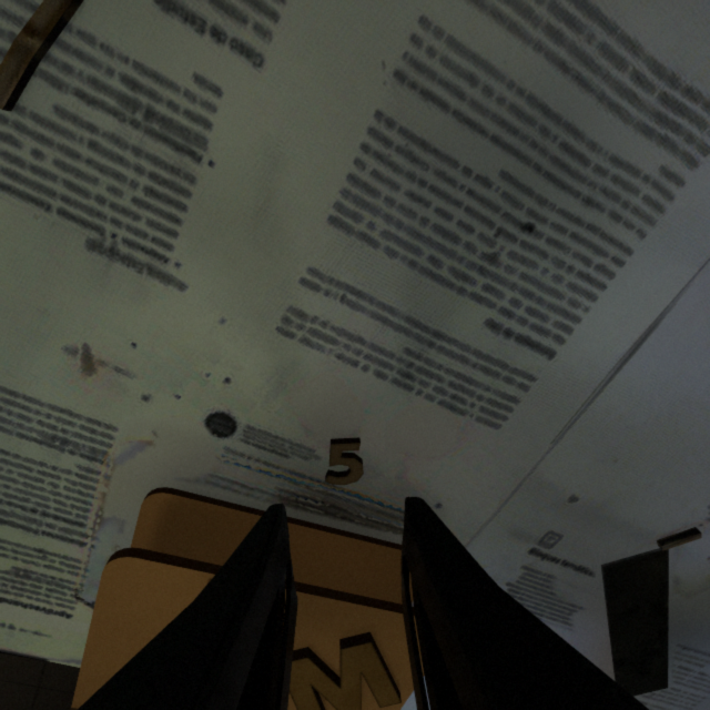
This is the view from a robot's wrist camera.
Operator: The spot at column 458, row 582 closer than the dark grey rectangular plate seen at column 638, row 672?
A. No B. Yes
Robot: B
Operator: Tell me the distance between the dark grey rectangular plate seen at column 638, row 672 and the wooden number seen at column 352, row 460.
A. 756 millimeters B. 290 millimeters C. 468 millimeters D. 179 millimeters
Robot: D
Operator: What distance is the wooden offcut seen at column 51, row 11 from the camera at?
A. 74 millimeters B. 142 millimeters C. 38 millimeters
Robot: A
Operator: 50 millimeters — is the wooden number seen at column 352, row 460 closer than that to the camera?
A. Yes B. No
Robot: B
